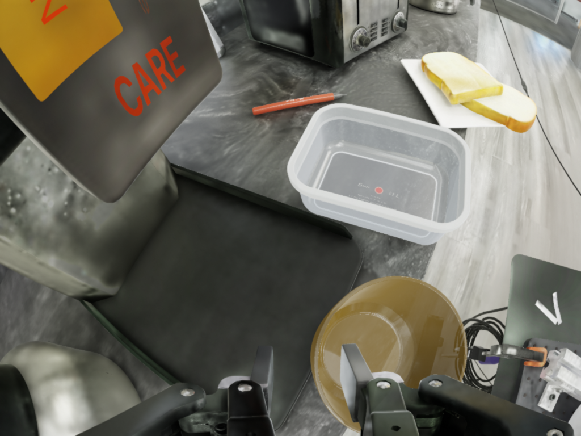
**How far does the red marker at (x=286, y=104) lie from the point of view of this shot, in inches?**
15.8 inches.

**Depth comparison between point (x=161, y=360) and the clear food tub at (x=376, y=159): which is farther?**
The clear food tub at (x=376, y=159).

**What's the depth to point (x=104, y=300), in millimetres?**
280 millimetres.

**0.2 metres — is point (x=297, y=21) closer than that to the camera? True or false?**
False.

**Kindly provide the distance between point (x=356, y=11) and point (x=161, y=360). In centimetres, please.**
55.4 centimetres.

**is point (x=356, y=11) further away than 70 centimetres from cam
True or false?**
False.

